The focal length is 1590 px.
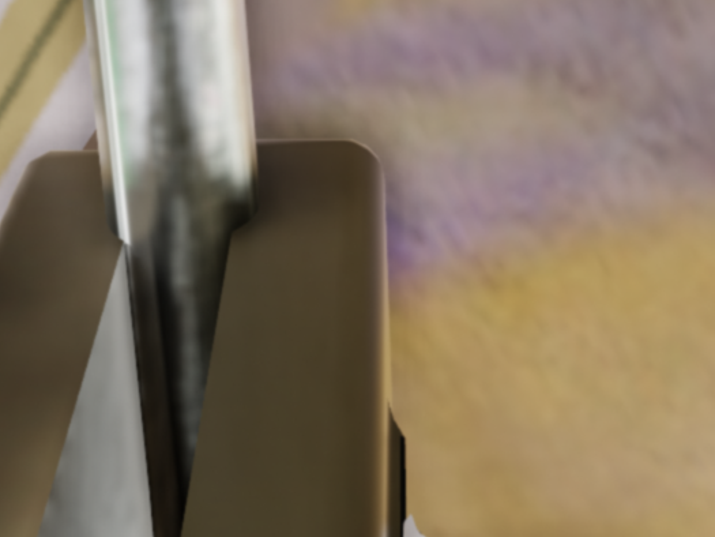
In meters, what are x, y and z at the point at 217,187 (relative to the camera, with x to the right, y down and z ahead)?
(-0.006, -0.003, 0.066)

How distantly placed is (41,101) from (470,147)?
0.024 metres

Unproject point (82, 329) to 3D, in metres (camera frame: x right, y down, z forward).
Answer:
(-0.011, 0.002, 0.062)

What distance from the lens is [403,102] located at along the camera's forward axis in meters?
0.088

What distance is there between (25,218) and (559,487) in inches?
1.78

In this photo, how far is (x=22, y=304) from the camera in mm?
63

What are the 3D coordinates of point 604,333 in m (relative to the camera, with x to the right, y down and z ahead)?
(0.015, 0.004, 0.095)

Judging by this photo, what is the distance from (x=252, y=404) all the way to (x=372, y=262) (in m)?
0.012

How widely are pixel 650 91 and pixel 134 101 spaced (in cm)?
3.5

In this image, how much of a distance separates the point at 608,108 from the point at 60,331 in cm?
3.8

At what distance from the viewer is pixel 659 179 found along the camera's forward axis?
0.295 ft

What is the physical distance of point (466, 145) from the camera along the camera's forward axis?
3.50 inches

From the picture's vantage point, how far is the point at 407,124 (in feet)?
0.290

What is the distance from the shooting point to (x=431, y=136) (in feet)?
0.291

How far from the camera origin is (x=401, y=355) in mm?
96

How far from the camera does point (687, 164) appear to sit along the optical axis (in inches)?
3.52

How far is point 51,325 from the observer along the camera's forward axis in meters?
0.062
